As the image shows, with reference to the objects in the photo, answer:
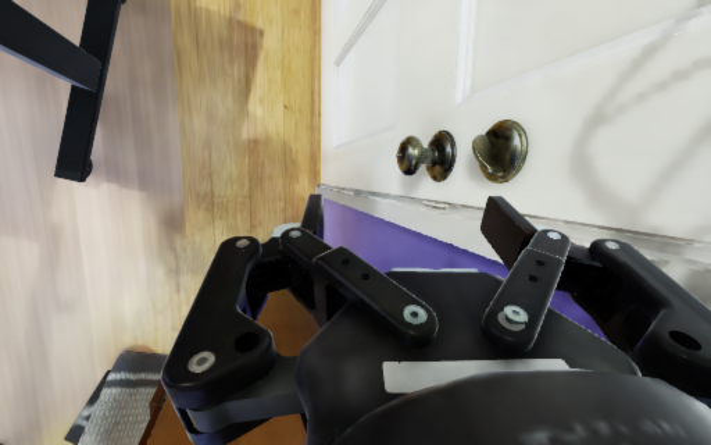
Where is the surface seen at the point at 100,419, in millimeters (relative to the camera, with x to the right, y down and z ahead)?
(-920, 710, 1075)

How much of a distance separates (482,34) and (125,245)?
50.44 inches

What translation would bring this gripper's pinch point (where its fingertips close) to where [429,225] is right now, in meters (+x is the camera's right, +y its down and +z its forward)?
(0.077, 0.018, 0.241)

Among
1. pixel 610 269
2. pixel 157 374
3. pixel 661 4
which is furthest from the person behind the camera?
pixel 157 374

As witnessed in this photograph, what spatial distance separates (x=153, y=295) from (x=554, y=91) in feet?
4.474

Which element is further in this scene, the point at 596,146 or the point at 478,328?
the point at 596,146

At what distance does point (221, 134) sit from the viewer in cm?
113.4

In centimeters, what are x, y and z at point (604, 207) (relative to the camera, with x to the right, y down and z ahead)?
(18.3, -1.1, 21.9)

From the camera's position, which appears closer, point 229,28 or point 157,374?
point 229,28

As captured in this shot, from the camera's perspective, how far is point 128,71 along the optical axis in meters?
1.020

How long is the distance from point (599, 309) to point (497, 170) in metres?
0.205

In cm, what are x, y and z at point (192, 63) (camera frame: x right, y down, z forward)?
(-58.7, -57.2, 107.2)

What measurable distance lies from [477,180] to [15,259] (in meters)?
1.459

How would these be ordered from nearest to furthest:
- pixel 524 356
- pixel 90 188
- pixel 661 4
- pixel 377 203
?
pixel 524 356, pixel 661 4, pixel 377 203, pixel 90 188

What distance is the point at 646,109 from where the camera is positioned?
193 millimetres

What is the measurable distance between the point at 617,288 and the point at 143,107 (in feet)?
4.369

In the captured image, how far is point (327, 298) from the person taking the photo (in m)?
0.097

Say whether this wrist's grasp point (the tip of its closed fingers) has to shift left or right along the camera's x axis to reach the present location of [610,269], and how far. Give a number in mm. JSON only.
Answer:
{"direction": "right", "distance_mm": 64}

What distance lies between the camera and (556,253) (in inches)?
4.11

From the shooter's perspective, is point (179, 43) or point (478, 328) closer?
point (478, 328)

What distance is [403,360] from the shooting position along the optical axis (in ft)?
0.226

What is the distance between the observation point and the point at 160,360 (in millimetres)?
1185

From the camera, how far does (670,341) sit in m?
0.073

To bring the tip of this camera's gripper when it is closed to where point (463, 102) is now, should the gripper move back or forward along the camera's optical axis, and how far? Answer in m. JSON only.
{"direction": "forward", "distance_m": 0.202}

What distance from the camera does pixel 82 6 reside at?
3.146 ft

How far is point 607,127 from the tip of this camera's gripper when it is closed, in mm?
172

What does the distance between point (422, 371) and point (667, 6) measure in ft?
0.933
